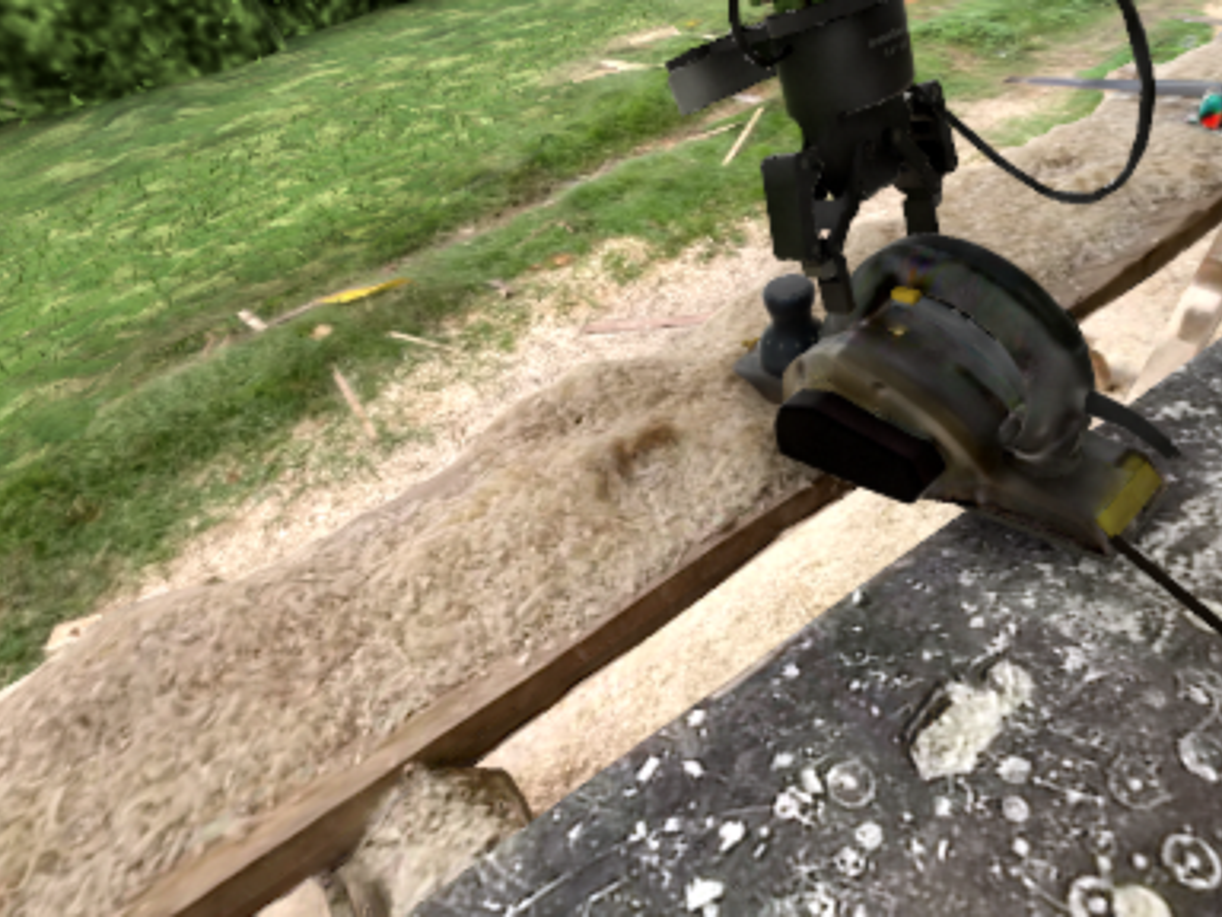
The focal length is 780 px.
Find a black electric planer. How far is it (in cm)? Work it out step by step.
Location: (895, 418)
Edges: (764, 305), (1148, 455)
Apparent size = √((1148 - 764)² + (455 - 305)²) = 412 px
Physical size ≈ 27.4 cm
Depth = focal length · physical size / apparent size = 780 · 27.4 / 412 = 51.9 cm
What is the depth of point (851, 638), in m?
0.452
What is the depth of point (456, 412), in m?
2.187
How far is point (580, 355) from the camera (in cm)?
232.1
